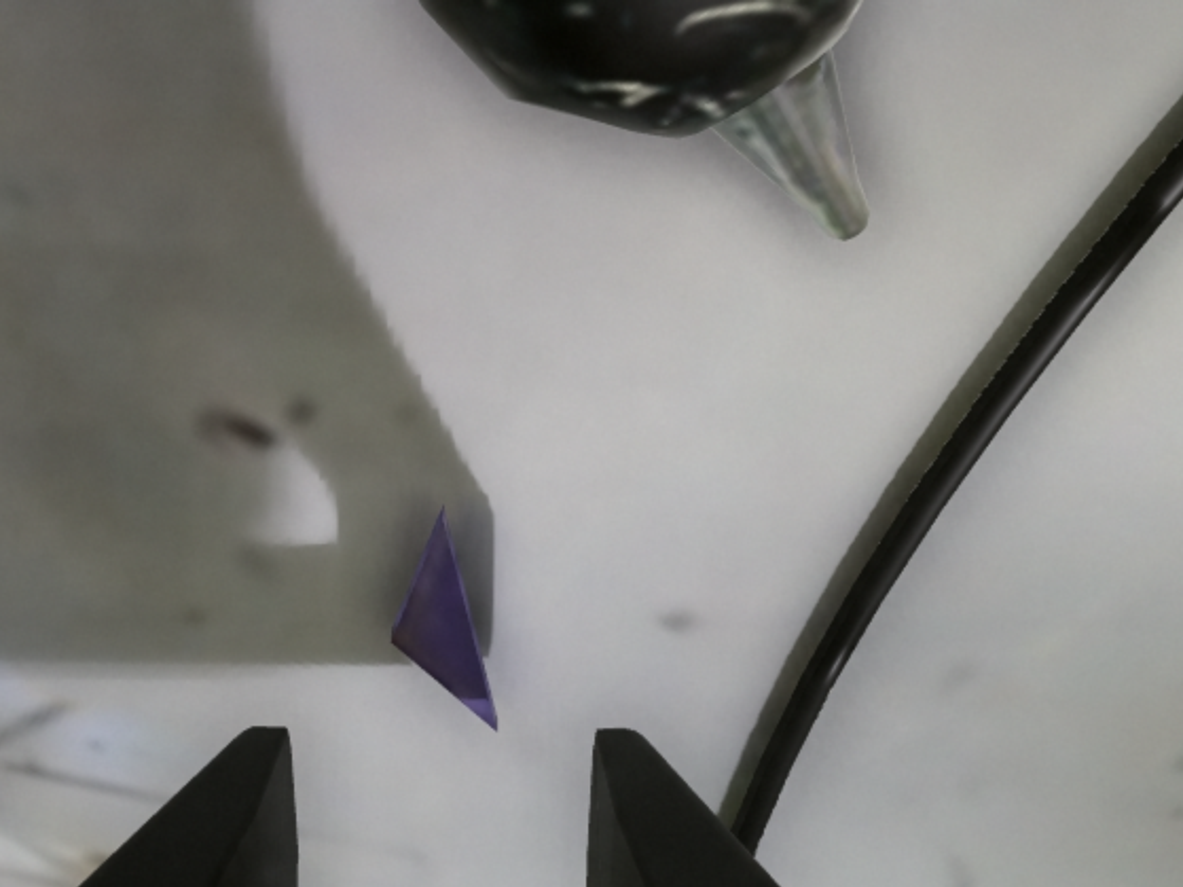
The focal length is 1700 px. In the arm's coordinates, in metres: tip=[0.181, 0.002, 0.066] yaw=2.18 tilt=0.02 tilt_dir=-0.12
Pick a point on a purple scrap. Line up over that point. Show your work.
Purple scrap: at (451, 638)
Spot straight below the gripper: (448, 677)
Gap right in the picture ≈ 0.000 m
Gap up in the picture ≈ 0.004 m
Picture right, in the arm's axes = (cos(yaw), sin(yaw)) = (cos(2.18), sin(2.18)) = (-0.572, 0.820)
Picture up, in the arm's axes = (-sin(yaw), cos(yaw)) = (-0.820, -0.572)
Move = gap right × picture right + gap up × picture up = 0.000 × (-0.572, 0.820) + 0.004 × (-0.820, -0.572) = (-0.003, -0.002) m
Goal = tip + move = (0.181, 0.002) + (-0.003, -0.002) = (0.178, 0.000) m
Distance to move = √((-0.003)² + (-0.002)²) = 0.004 m
Lined up already (within 0.02 m)? 0.004 < 0.02, so yes
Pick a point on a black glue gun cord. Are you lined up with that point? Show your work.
Black glue gun cord: at (951, 475)
Spot straight below the gripper: (448, 677)
Gap right in the picture ≈ 0.035 m
Gap up in the picture ≈ 0.018 m
Picture right, in the arm's axes = (cos(yaw), sin(yaw)) = (cos(2.18), sin(2.18)) = (-0.572, 0.820)
Picture up, in the arm's axes = (-sin(yaw), cos(yaw)) = (-0.820, -0.572)
Move = gap right × picture right + gap up × picture up = 0.035 × (-0.572, 0.820) + 0.018 × (-0.820, -0.572) = (-0.035, 0.018) m
Goal = tip + move = (0.181, 0.002) + (-0.035, 0.018) = (0.146, 0.020) m
Distance to move = √((-0.035)² + 0.018²) = 0.039 m
Lined up (within 0.02 m)? 0.039 ≥ 0.02, so no
